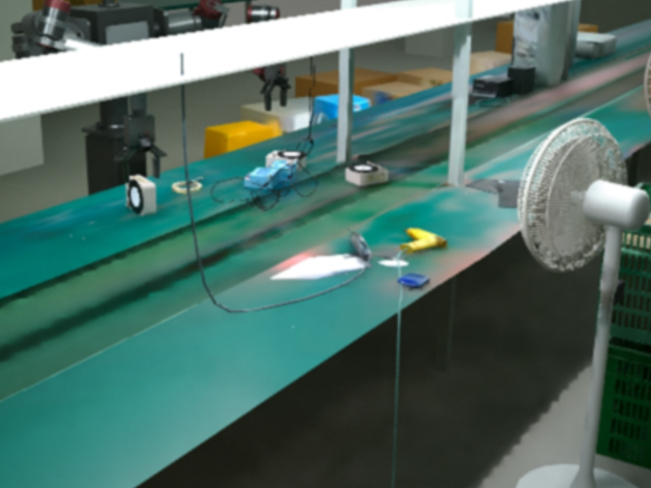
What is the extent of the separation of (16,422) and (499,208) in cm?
179.3

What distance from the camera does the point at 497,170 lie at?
3.625 metres

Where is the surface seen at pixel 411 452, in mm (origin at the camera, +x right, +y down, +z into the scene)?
(267, 646, 3128)

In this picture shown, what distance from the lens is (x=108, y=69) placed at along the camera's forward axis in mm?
2183

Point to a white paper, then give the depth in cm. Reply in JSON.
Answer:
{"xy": [343, 265], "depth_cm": 266.8}

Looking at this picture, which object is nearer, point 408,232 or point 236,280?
point 236,280

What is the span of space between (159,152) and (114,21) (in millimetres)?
636

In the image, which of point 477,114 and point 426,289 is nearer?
point 426,289

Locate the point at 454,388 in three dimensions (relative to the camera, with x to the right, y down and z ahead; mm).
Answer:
(454, 509, 3533)

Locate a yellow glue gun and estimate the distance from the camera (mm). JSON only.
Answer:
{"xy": [423, 239], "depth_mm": 2807}

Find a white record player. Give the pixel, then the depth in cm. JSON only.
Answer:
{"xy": [138, 186], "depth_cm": 297.6}

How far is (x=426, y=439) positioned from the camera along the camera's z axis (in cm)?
320.2

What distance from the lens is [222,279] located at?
2583mm

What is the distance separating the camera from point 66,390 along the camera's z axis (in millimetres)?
1979

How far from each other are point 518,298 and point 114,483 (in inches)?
114.59

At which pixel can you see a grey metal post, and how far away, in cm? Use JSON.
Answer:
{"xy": [343, 103], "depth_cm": 357.1}

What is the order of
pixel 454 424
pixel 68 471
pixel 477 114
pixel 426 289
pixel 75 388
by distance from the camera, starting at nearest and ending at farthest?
pixel 68 471 → pixel 75 388 → pixel 426 289 → pixel 454 424 → pixel 477 114

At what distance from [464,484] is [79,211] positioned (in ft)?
4.613

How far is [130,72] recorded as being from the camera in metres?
2.156

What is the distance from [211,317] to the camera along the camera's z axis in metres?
2.331

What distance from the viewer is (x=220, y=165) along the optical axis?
358.1 cm
